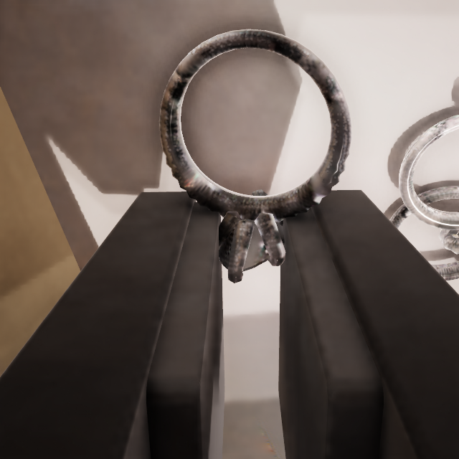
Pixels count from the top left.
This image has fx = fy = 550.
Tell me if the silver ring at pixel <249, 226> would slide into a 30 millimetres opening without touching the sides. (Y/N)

Y

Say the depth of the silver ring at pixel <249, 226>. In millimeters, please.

approx. 56 millimetres

